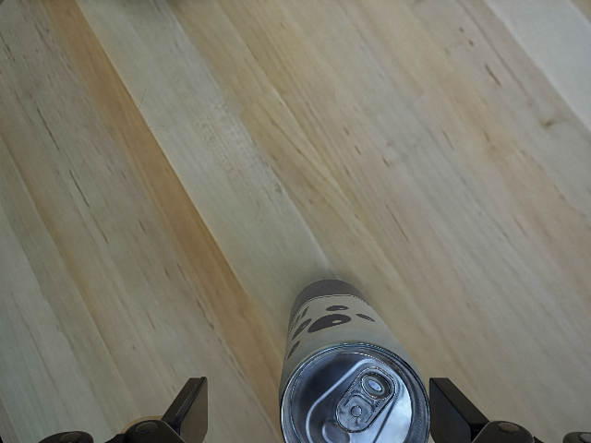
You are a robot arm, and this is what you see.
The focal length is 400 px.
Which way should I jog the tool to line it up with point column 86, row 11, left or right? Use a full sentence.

The side of the gripper that point column 86, row 11 is on is the left.

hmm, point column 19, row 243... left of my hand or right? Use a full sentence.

Relative to my fingers, point column 19, row 243 is on my left.

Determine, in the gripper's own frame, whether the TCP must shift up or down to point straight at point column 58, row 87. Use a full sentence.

In the gripper's frame, pointing straight at point column 58, row 87 requires the gripper to move up.

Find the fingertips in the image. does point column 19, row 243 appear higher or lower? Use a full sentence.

Point column 19, row 243 is higher in the image.

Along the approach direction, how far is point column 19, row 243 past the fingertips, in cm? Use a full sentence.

For the fingertips to be even with point column 19, row 243, the arm must advance 19.7 cm.

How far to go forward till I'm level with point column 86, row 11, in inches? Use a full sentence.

For the fingertips to be even with point column 86, row 11, the arm must advance 6.7 in.

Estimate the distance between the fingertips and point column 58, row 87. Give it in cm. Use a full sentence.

The distance separating point column 58, row 87 from the fingertips is 33.6 cm.

